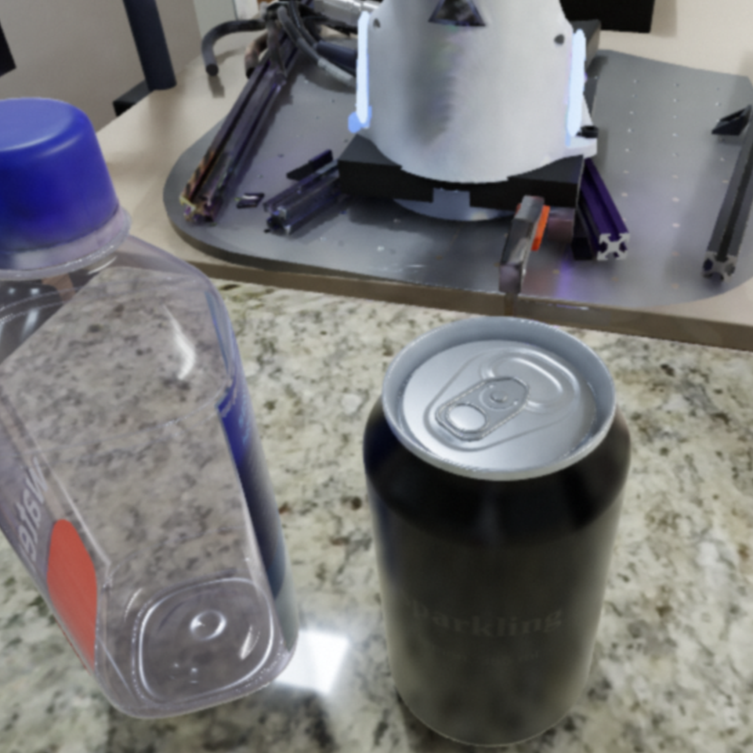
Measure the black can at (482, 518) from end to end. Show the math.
Real size ~ 12.3 cm
Edge pixels: (440, 733), (523, 318)
Size in pixels = sqrt((523 - 440)**2 + (733 - 318)**2) = 423 px
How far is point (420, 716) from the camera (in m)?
0.23
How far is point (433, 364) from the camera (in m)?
0.19
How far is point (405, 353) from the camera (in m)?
0.19
